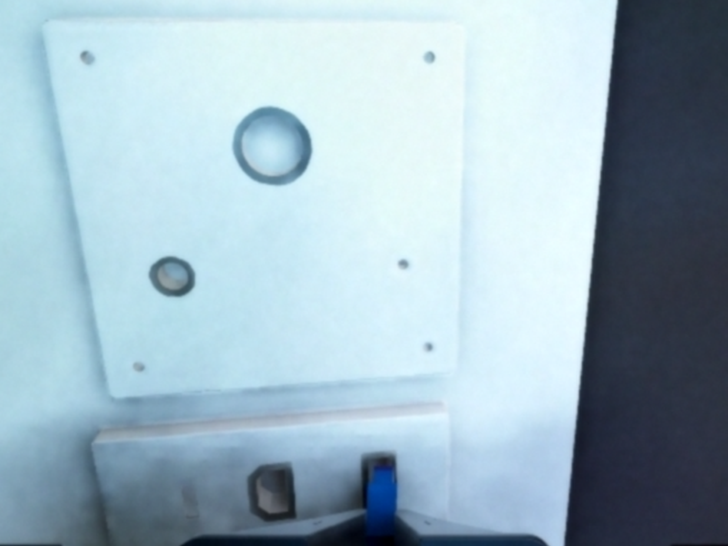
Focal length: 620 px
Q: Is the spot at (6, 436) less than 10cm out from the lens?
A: nope
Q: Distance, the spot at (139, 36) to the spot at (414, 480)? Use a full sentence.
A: distance from the spot at (139, 36) to the spot at (414, 480) is roughly 16.4cm
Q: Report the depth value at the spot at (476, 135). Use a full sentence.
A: The estimated depth of the spot at (476, 135) from the camera is 19.0cm.
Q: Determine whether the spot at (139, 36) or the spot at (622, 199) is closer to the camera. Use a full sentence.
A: Between the spot at (139, 36) and the spot at (622, 199), the lens is nearest to the spot at (139, 36).
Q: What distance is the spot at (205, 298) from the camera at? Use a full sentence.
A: From the viewpoint of this photo, the spot at (205, 298) is 19.2cm away.
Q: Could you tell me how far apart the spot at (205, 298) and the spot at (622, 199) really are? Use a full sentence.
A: Measured point to point, the spot at (205, 298) and the spot at (622, 199) are 14.2cm apart.
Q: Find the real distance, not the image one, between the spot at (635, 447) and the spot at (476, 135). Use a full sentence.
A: The spot at (476, 135) lies at a distance from the spot at (635, 447) of about 14.5cm.
